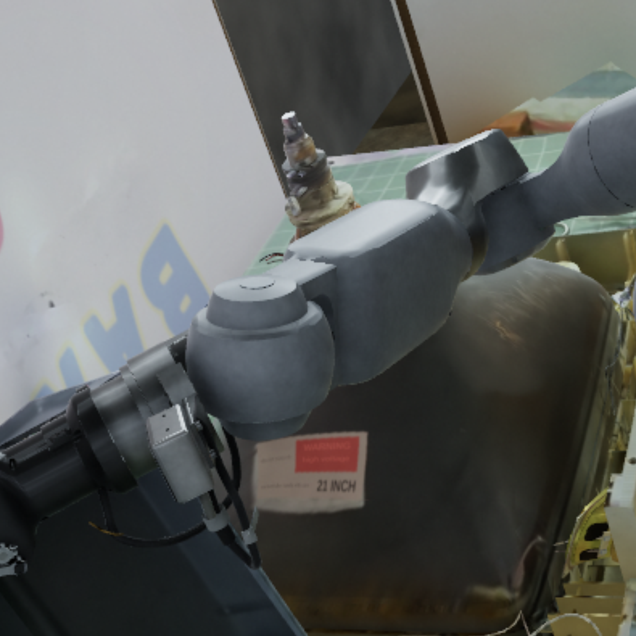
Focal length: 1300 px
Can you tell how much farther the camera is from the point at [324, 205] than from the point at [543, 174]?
Roughly 196mm.

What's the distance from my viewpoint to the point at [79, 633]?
The point at [79, 633] sits about 933mm away.

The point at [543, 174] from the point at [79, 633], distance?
502mm or so.

